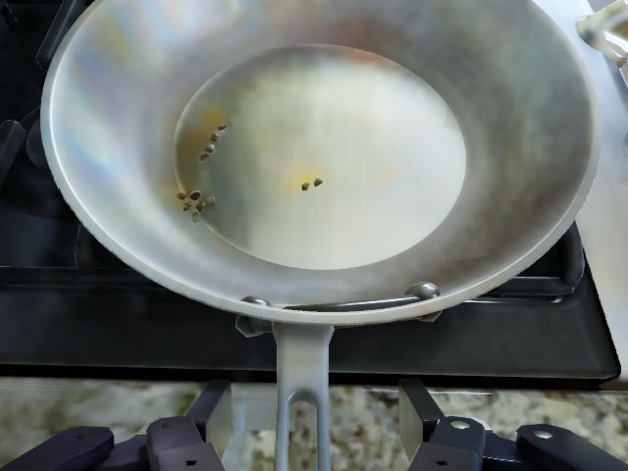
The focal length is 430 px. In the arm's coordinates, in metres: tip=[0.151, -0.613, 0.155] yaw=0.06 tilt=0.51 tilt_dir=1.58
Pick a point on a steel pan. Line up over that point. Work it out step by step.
Steel pan: at (459, 138)
Spot straight below the gripper: (311, 421)
Offset right in the picture ~ 0.090 m
Offset up in the picture ~ 0.158 m
Picture right, in the arm's axes = (cos(yaw), sin(yaw)) = (cos(0.06), sin(0.06)) = (0.998, 0.060)
Picture up, in the arm's axes = (-sin(yaw), cos(yaw)) = (-0.060, 0.998)
Move = offset right * picture right + offset up * picture up = 0.090 * (0.998, 0.060) + 0.158 * (-0.060, 0.998) = (0.080, 0.163) m
New position = tip + move = (0.151, -0.613) + (0.080, 0.163) = (0.231, -0.450) m
Length of the move = sqrt(0.080**2 + 0.163**2) = 0.182 m
Lined up before the move (within 0.02 m)? 0.182 >= 0.02, so no
